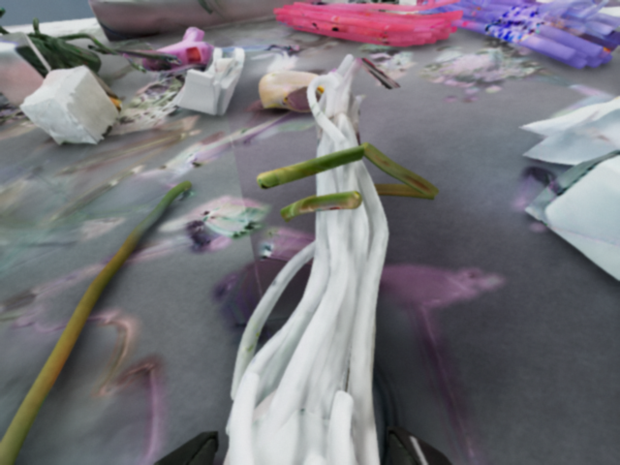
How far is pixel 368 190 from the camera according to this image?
0.379ft

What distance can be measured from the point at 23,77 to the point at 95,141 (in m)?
0.134

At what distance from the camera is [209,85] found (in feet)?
0.812

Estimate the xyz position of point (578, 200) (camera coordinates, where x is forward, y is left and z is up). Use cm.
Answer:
(14.3, -15.6, 1.9)

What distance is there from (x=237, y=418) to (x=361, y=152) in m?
0.113

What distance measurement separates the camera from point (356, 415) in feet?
0.208

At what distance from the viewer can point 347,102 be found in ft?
0.544

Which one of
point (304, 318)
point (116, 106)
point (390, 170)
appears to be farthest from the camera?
point (116, 106)

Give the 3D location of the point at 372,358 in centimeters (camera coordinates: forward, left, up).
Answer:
(8.0, -2.0, -4.1)

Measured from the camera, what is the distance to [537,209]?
16.2cm

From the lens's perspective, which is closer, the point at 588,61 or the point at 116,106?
the point at 116,106

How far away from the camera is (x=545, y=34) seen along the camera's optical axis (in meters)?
0.320

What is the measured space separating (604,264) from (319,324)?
17.0cm

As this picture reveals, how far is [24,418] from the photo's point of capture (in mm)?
100

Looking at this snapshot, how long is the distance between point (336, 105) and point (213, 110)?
17.3 centimetres

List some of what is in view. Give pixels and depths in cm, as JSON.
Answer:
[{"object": "yellow-green stem", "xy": [415, 189], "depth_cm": 13.9}, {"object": "white block", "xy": [82, 98], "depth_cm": 23.2}, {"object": "white plastic holder", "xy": [219, 92], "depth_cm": 26.8}]

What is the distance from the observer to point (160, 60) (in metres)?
0.333

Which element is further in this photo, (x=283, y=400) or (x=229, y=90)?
(x=229, y=90)
